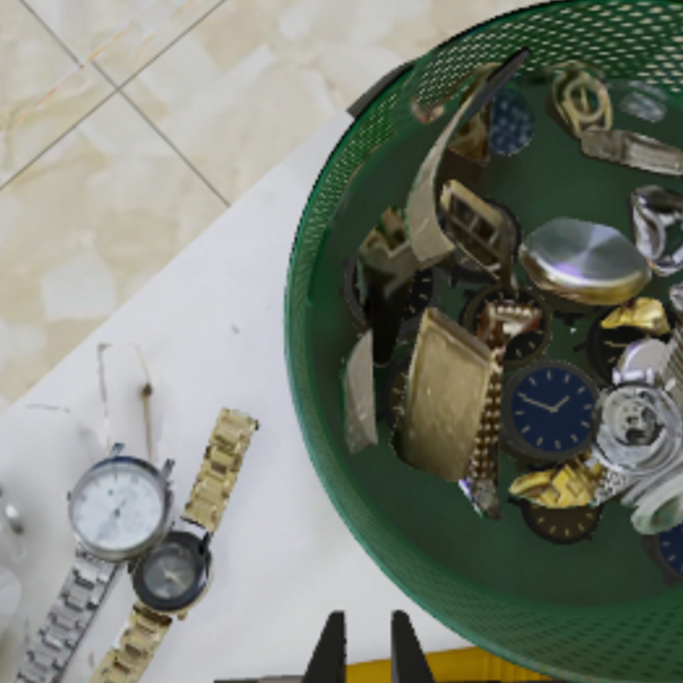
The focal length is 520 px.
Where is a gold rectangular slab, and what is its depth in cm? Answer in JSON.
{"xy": [436, 428], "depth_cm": 17.4}
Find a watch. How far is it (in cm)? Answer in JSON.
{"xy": [543, 392], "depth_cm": 19.5}
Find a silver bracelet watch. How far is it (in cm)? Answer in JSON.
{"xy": [108, 517], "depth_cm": 19.6}
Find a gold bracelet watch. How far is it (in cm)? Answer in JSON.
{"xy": [160, 577], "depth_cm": 20.2}
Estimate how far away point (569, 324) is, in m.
0.213
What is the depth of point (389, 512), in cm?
21.2
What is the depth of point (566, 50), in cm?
20.9
